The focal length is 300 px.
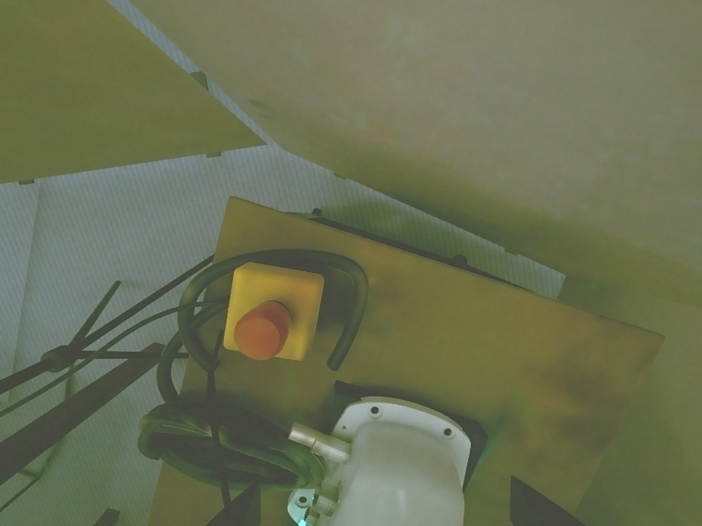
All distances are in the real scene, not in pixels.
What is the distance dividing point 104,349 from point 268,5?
310 millimetres

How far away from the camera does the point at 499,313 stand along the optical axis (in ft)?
1.042

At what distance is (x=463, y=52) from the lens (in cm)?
14.4

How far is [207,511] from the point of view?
358 mm

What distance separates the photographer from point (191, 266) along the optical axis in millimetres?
895

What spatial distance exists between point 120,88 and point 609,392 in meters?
0.722

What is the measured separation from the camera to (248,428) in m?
0.309

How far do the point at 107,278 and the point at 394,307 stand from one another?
3.208ft

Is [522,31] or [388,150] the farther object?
[388,150]

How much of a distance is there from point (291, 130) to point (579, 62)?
44.4cm

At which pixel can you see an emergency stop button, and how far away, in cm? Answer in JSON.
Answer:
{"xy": [273, 321], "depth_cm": 20.7}

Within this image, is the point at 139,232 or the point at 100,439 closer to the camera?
the point at 139,232

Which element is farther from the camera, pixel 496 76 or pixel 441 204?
pixel 441 204

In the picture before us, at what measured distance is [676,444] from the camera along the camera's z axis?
0.522m

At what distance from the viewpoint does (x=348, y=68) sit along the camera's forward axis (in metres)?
0.206

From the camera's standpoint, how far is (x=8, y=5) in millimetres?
250

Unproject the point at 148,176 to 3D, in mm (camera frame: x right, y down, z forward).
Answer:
(-581, -248, 853)

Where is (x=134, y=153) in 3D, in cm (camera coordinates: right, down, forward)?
(-52.5, -26.5, 72.2)
